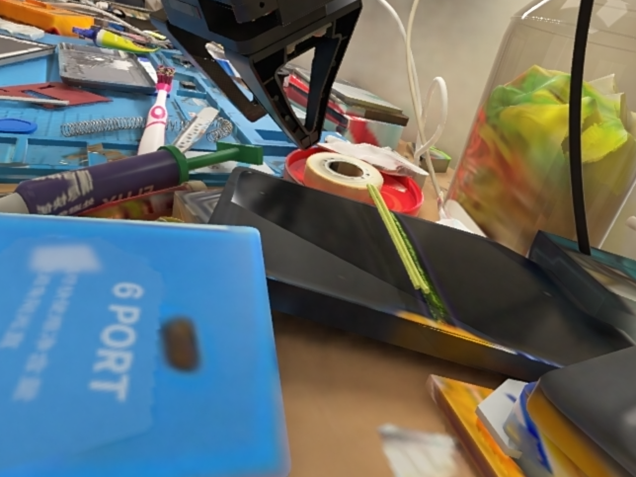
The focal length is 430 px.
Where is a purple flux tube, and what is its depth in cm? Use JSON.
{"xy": [90, 193], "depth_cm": 18.9}
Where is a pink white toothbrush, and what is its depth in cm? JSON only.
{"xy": [159, 118], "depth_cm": 30.2}
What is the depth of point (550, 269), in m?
0.223
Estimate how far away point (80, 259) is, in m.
0.112
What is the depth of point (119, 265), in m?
0.113
